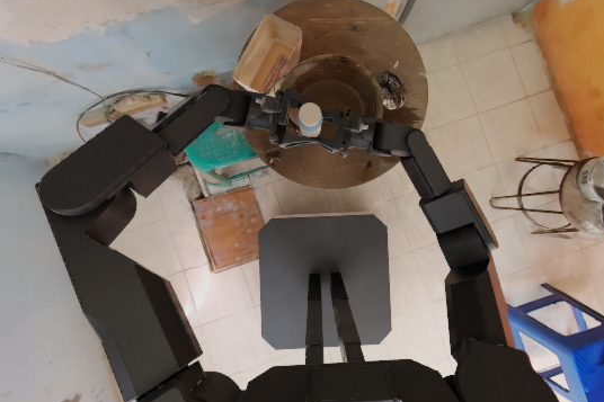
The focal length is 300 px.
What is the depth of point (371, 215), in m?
1.419
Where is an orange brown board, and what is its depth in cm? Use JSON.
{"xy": [229, 220], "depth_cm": 164.0}
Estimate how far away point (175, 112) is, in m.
0.517
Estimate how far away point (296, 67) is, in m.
0.762
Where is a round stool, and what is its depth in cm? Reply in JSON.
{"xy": [579, 212], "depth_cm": 124.5}
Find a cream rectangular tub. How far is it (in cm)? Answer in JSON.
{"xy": [268, 42], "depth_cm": 87.7}
